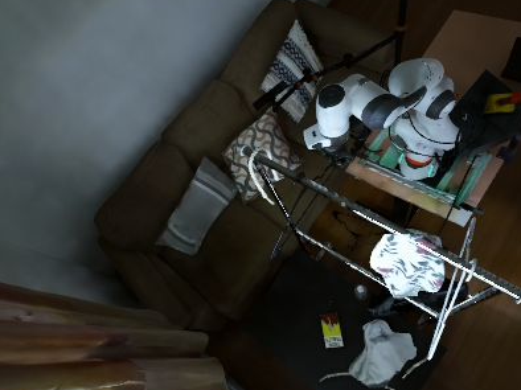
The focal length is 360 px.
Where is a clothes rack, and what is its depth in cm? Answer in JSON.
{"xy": [488, 278], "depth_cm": 77.8}
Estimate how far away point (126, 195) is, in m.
2.21
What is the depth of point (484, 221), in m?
2.29
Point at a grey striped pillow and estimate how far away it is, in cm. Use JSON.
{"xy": [206, 184], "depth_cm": 228.7}
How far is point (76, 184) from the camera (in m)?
2.21
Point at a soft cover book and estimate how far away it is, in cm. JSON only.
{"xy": [335, 332], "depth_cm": 189.9}
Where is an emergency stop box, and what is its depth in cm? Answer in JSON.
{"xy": [499, 101], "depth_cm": 162.3}
